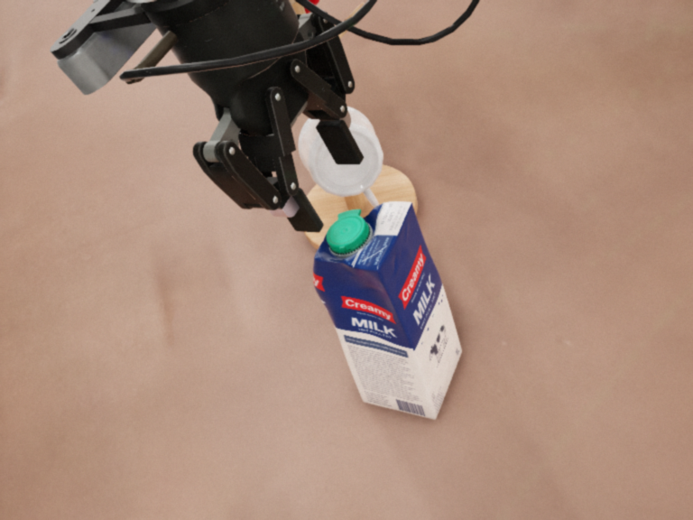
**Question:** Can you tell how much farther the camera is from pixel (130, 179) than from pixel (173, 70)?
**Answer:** 61.6 cm

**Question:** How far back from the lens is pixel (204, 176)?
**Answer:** 98.8 cm

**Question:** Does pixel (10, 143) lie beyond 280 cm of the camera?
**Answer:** no

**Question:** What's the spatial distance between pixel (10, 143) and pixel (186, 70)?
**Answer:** 82.5 cm

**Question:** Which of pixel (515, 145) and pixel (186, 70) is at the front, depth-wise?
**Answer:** pixel (186, 70)

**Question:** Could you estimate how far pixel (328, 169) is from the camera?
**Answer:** 71.5 cm

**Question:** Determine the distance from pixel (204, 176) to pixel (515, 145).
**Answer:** 36.5 cm

